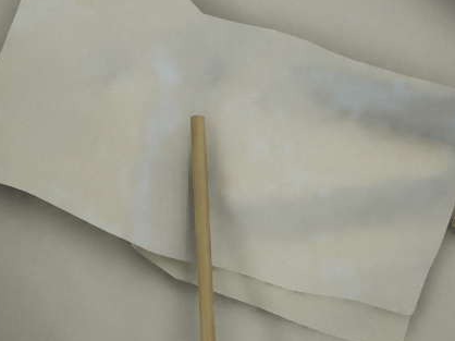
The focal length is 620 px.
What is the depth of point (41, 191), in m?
0.217
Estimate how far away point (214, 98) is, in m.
0.232
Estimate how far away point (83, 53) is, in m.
0.219
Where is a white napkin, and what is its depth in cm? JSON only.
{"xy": [292, 112], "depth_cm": 22.9}
